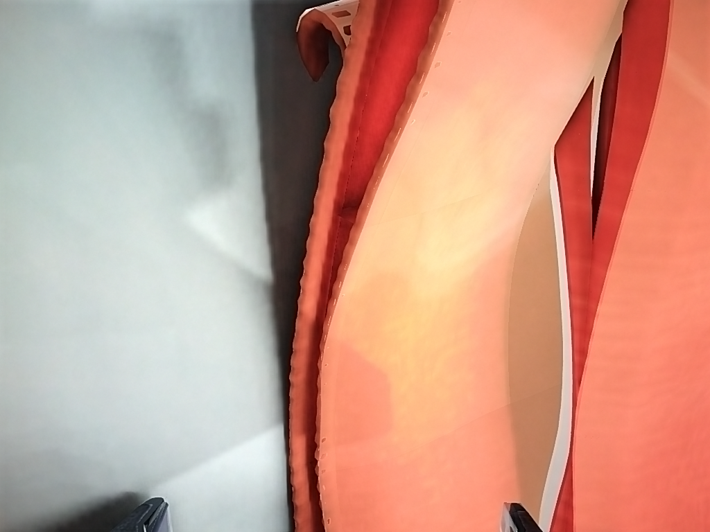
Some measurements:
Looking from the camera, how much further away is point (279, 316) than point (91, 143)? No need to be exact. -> 2 centimetres
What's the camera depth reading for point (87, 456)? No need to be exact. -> 10 centimetres
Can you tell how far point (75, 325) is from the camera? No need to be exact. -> 10 centimetres
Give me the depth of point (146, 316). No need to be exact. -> 10 centimetres
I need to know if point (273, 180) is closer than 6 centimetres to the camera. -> no
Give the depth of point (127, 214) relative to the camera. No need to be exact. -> 10 centimetres
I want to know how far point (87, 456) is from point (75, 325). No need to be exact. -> 2 centimetres
